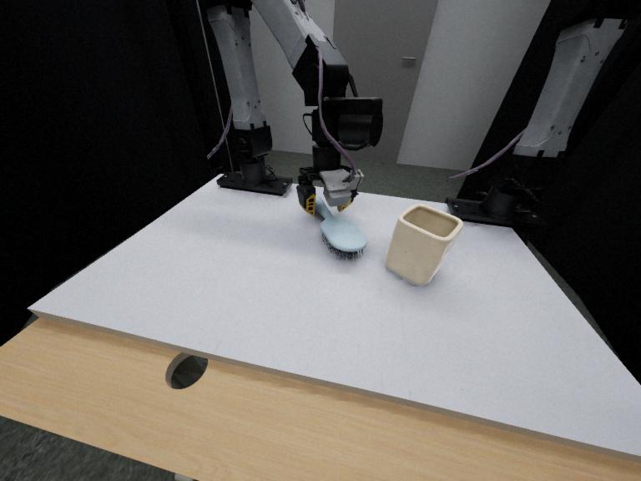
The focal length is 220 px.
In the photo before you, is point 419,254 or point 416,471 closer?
point 416,471

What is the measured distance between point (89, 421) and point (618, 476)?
0.54m

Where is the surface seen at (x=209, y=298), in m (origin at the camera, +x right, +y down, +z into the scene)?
(-0.170, 0.088, 0.336)

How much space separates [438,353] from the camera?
0.29 metres

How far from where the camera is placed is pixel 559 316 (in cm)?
33.8

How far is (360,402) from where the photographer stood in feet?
0.84

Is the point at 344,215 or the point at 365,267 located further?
the point at 344,215

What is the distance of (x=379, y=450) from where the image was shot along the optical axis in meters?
0.23

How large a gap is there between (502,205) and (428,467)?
0.51m

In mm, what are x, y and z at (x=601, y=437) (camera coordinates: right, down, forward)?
(288, 202, 226)

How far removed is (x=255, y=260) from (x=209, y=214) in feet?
0.66

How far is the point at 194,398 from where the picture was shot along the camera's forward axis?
254 mm

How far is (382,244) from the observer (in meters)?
0.46

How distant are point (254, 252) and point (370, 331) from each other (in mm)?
249

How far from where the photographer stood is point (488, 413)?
0.780 ft

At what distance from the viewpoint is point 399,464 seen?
0.717 feet

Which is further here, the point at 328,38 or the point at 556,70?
the point at 556,70

